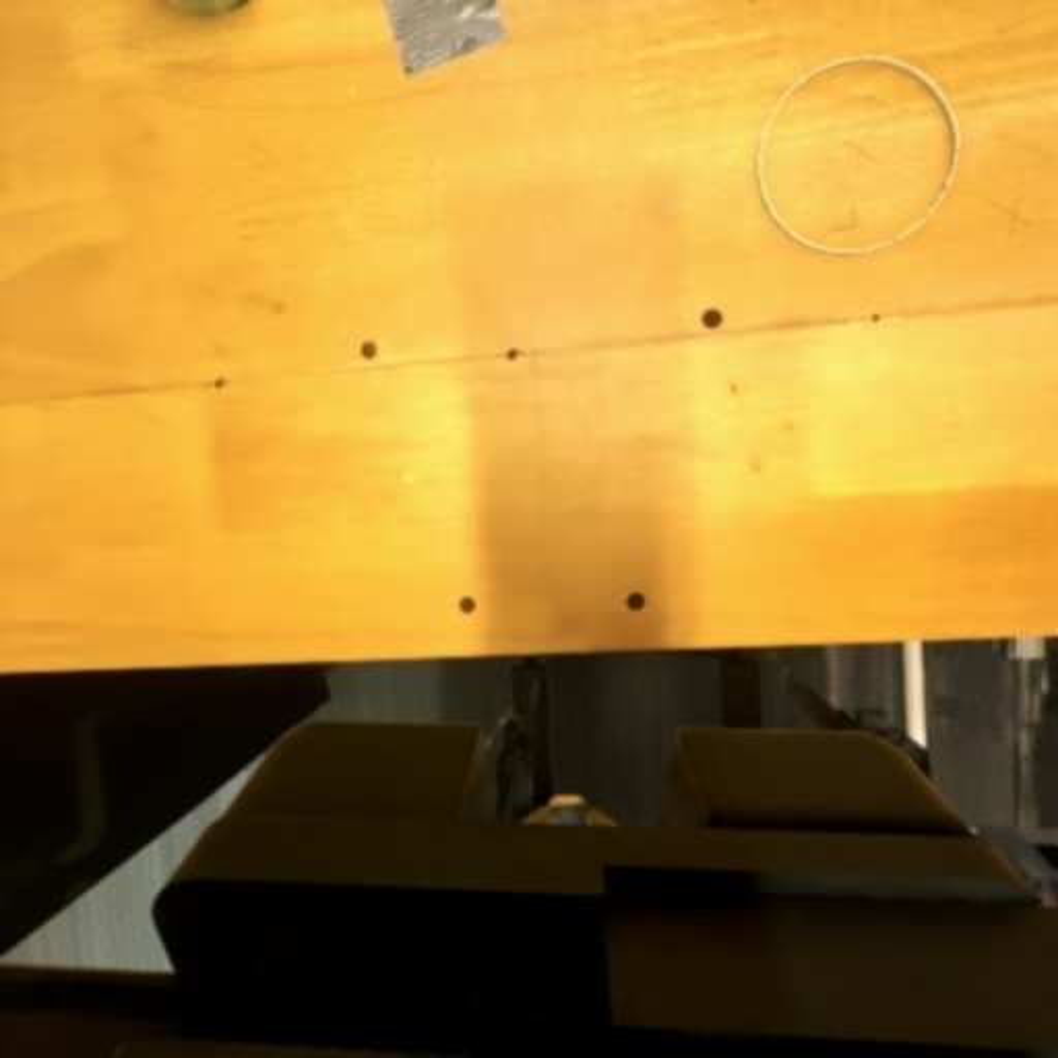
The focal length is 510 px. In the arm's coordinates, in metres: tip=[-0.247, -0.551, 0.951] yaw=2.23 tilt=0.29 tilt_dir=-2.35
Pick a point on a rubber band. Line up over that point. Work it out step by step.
Rubber band: pixel (953, 151)
Where the gripper would land: (578, 537)
Offset right in the image ≈ 0.158 m
Offset up in the image ≈ 0.233 m
Image right, in the arm's axes = (cos(yaw), sin(yaw)) = (cos(2.23), sin(2.23)) = (-0.612, 0.790)
Image up, in the arm's axes = (-sin(yaw), cos(yaw)) = (-0.790, -0.612)
Move = offset right × image right + offset up × image up = 0.158 × (-0.612, 0.790) + 0.233 × (-0.790, -0.612) = (-0.281, -0.018) m
New position = tip + move = (-0.247, -0.551) + (-0.281, -0.018) = (-0.528, -0.569) m
Distance to move = √((-0.281)² + (-0.018)²) = 0.282 m
Lined up already (within 0.02 m)? 0.282 ≥ 0.02, so no
